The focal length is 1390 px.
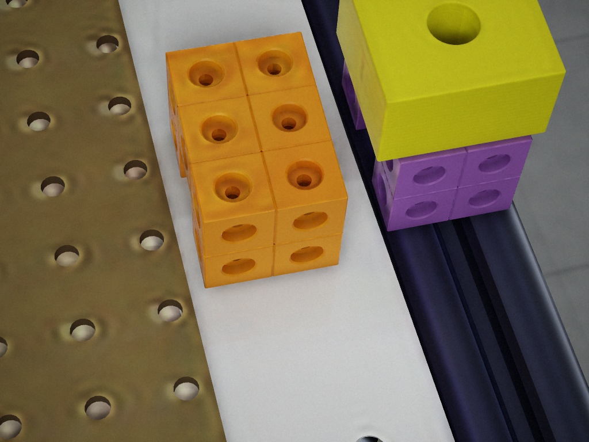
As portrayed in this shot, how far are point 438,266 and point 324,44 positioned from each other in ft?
0.304

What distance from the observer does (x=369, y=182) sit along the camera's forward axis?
1.472ft

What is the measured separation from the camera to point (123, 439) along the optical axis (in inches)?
15.34

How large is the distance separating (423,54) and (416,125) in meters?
0.020

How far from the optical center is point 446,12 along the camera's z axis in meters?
0.401

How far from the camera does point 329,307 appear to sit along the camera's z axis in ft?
1.372

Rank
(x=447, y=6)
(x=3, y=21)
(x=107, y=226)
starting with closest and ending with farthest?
(x=447, y=6), (x=107, y=226), (x=3, y=21)

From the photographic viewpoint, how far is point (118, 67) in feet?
1.491

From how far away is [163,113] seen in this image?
451 millimetres

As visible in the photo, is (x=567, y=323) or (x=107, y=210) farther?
(x=567, y=323)

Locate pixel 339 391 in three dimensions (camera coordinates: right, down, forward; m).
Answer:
(0.013, 0.050, 0.404)

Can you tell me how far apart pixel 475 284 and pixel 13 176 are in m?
0.150

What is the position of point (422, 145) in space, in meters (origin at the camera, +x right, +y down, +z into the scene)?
(0.037, -0.022, 0.401)

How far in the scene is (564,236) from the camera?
1586mm

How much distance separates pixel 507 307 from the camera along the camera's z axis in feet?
1.404

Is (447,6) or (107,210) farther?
(107,210)
